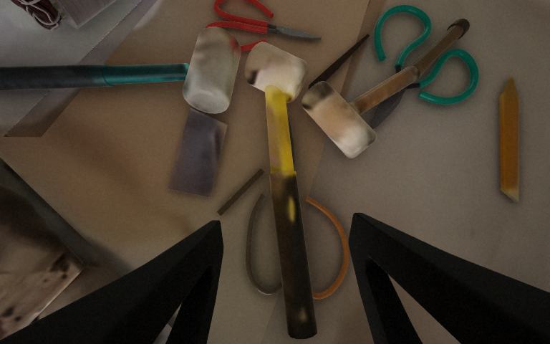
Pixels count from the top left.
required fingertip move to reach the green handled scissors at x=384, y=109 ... Right by 5.0 in / up by 0.2 in / forward by 8.3 in
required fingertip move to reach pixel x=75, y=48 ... Left by 10.2 in / up by 2.9 in / forward by 10.4 in
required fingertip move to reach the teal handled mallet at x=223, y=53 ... Left by 2.3 in / up by 2.5 in / forward by 7.9 in
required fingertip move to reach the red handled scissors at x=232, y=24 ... Left by 2.4 in / up by 4.0 in / forward by 11.2 in
